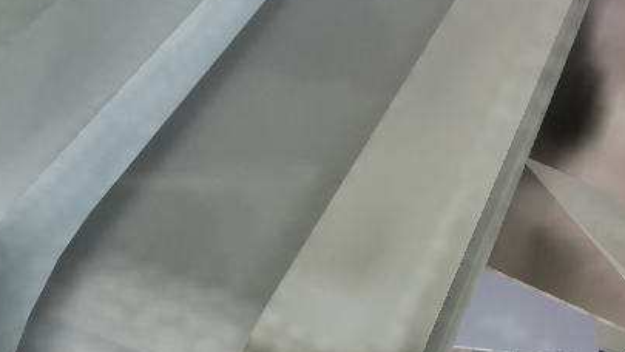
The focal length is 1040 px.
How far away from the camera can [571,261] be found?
178 mm

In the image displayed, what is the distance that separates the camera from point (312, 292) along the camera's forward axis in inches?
5.47

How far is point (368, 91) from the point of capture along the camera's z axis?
21.4cm

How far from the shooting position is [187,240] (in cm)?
17.4

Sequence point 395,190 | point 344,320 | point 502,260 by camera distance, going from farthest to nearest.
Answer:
1. point 502,260
2. point 395,190
3. point 344,320

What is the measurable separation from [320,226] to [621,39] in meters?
0.131

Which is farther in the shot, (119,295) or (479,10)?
(479,10)

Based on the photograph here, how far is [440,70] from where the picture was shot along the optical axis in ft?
0.614

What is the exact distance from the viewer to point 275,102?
21.0 centimetres

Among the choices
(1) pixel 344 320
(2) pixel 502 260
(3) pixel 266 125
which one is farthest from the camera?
(3) pixel 266 125

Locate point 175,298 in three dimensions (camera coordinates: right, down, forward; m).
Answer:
(-0.022, 0.019, 0.164)

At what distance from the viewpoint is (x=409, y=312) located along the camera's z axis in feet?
0.462

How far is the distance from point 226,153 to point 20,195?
0.184ft

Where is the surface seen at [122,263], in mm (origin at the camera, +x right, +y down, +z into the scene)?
(-31, 14, 170)

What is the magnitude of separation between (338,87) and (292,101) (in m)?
0.011

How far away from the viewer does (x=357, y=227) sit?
0.494 ft

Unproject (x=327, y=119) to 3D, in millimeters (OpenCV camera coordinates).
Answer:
(3, -11, 205)

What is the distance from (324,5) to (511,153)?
0.083 m

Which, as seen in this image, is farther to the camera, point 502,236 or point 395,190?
point 502,236

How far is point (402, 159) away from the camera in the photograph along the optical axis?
16.5 cm

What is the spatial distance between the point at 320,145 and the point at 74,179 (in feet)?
0.185
